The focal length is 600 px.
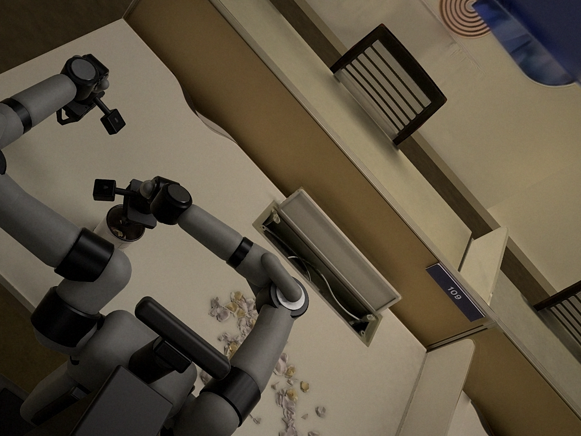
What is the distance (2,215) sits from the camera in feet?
3.06

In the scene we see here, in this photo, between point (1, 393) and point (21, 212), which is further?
point (1, 393)

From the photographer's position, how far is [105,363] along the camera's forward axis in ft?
3.24

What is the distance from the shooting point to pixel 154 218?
4.198 ft

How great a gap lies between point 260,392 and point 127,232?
59.4 centimetres

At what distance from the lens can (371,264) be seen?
1809 millimetres

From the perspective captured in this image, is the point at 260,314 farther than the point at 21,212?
Yes

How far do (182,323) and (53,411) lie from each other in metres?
0.36

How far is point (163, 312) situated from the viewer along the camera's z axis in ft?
3.02

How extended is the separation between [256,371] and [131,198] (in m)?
0.48

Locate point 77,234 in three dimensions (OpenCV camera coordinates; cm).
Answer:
(-34.7, 2.7, 97.7)

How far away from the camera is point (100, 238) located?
1.00 metres

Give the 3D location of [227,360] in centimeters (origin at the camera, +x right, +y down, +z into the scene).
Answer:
(-10.1, 22.8, 95.9)

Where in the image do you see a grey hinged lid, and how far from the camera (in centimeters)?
[330, 250], 183.1 centimeters

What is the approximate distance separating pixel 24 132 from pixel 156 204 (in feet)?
0.84

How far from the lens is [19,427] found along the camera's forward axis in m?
1.72

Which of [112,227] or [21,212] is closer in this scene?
[21,212]

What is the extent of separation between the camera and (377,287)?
183.9cm
